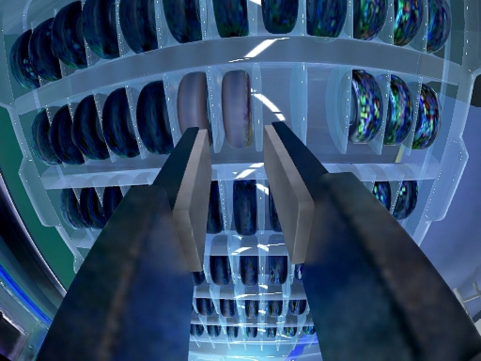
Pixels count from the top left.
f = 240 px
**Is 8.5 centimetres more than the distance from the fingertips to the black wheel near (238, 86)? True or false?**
True

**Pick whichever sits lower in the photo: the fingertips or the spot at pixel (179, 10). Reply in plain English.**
The fingertips are lower in the photo.

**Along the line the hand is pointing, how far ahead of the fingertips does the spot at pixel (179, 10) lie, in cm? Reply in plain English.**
The spot at pixel (179, 10) lies ahead of the gripper tips, along the gripper axis, by 2.9 centimetres.

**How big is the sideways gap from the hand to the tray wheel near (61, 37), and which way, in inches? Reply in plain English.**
To be in line with the tray wheel near (61, 37), the fingertips should slide 3.6 inches left.

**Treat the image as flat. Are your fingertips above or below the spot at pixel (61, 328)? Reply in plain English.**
In the image, the fingertips are above the spot at pixel (61, 328).

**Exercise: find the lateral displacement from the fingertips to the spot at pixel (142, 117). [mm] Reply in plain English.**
Taken left-right from the claw, the spot at pixel (142, 117) is located 46 millimetres left.

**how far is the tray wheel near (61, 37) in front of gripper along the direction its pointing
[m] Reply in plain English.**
Along the gripper's pointing direction, the tray wheel near (61, 37) lies ahead of the fingertips by 0.034 metres.

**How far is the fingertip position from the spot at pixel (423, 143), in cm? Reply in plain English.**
From the end effector fingertips to the spot at pixel (423, 143) it is 11.3 centimetres.

